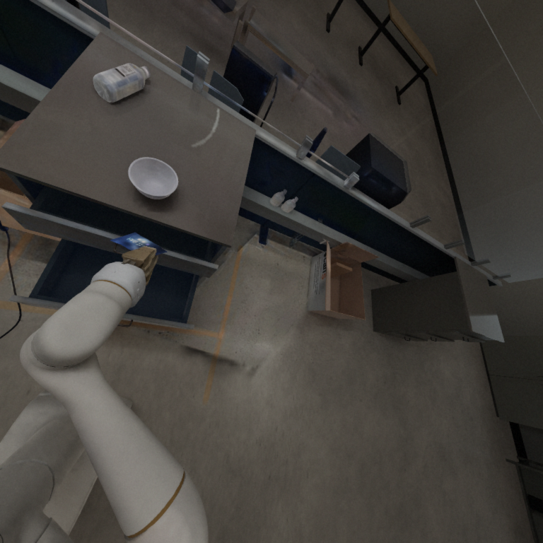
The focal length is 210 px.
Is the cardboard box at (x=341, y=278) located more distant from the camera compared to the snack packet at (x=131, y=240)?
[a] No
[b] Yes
b
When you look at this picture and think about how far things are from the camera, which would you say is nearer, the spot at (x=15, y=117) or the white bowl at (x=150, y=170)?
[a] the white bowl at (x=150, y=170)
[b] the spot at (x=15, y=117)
a
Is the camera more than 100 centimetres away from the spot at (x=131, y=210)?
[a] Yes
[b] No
b
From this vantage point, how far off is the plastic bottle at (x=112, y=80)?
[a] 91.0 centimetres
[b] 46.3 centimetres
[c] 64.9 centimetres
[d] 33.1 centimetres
c
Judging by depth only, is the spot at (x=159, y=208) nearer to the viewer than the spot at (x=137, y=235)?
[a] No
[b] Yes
a
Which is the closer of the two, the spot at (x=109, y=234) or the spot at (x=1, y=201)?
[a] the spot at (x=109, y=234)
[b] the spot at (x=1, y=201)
a
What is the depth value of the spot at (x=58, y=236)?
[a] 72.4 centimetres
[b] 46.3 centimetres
a
